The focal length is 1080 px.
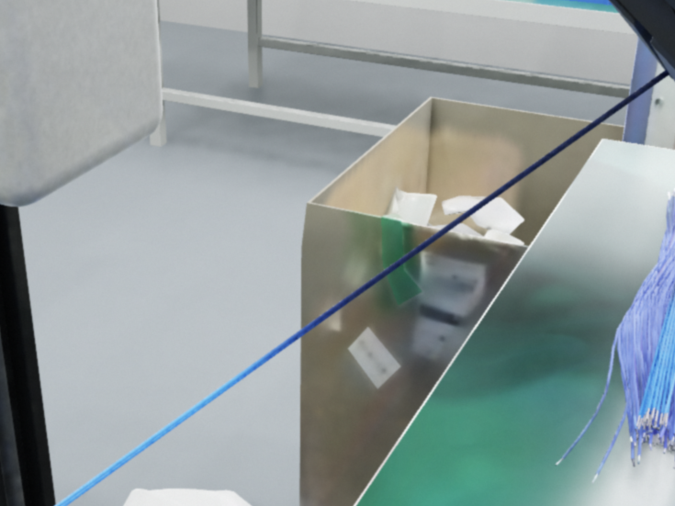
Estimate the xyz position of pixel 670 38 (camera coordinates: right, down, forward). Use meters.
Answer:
(0.110, -0.071, 0.363)

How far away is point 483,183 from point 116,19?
39.21 inches

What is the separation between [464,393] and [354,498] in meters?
0.81

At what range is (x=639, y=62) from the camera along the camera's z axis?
1011mm

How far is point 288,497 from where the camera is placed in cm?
179.0

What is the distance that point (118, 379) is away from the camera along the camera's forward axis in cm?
209.2

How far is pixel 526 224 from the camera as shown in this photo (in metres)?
1.61

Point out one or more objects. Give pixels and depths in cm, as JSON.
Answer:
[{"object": "blue wires", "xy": [631, 364], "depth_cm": 62.0}]

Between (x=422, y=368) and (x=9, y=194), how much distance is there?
2.301ft

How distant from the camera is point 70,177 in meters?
0.68

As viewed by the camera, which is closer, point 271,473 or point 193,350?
point 271,473

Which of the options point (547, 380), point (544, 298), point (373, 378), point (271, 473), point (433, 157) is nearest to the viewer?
point (547, 380)

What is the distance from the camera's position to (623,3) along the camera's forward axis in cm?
37.4

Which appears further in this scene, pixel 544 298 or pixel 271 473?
pixel 271 473

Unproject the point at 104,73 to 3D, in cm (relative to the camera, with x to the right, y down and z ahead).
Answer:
(-14.8, -11.3, 68.4)

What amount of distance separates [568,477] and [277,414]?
4.900 feet

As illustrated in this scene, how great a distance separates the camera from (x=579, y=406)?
1.943 ft

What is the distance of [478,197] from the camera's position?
1540 mm
